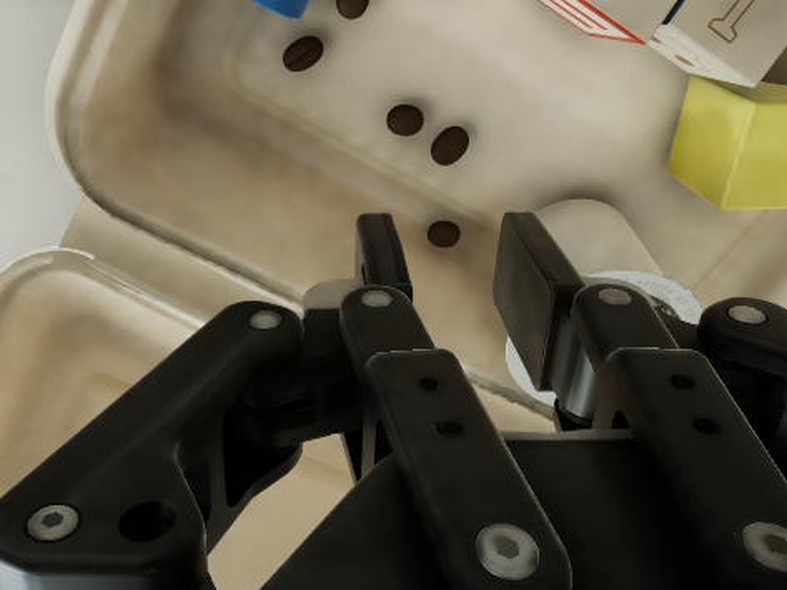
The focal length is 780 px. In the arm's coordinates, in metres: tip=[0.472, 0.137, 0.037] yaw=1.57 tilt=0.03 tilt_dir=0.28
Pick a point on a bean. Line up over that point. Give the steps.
Bean: at (458, 138)
Where the gripper would land: (399, 152)
Offset right in the picture: about 0.016 m
Offset up in the picture: about 0.006 m
Picture right, in the arm's axes = (cos(yaw), sin(yaw)) = (cos(1.57), sin(1.57)) = (0.001, 1.000)
Picture up, in the arm's axes = (-sin(yaw), cos(yaw)) = (-1.000, 0.001)
Move = offset right * picture right + offset up * picture up = 0.016 * (0.001, 1.000) + 0.006 * (-1.000, 0.001) = (-0.006, 0.016) m
Target = tip + move = (0.472, 0.137) + (-0.006, 0.016) = (0.466, 0.153) m
Distance to move = sqrt((-0.006)^2 + 0.016^2) = 0.017 m
Already lined up (within 0.02 m)? 0.017 < 0.02, so yes
